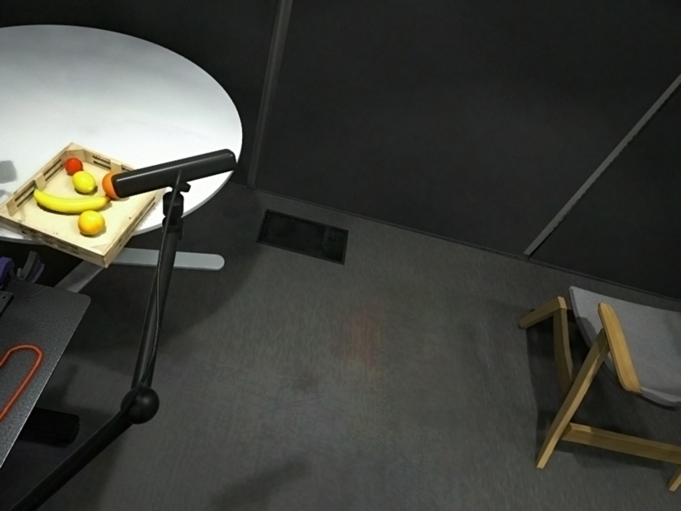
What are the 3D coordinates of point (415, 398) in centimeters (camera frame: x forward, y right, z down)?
(200.1, 32.3, 61.1)

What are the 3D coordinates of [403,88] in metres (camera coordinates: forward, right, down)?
(1.960, 0.263, -0.698)

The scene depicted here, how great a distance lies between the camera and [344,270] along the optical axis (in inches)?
91.19

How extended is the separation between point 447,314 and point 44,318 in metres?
1.764

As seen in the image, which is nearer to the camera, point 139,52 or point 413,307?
point 139,52

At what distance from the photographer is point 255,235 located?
229.6cm

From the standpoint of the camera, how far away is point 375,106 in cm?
203.4

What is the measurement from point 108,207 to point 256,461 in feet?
3.331

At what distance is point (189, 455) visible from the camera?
1.632 m

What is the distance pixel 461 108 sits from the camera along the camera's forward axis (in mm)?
2006

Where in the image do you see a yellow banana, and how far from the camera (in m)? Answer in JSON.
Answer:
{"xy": [52, 205], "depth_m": 1.181}

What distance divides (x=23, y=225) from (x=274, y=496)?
1.170 meters

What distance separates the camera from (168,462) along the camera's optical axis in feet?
5.255

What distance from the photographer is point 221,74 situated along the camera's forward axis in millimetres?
1983

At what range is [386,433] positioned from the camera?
6.142ft

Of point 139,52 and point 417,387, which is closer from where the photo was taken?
point 139,52

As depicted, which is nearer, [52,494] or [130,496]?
[52,494]

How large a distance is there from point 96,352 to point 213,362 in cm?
42.9
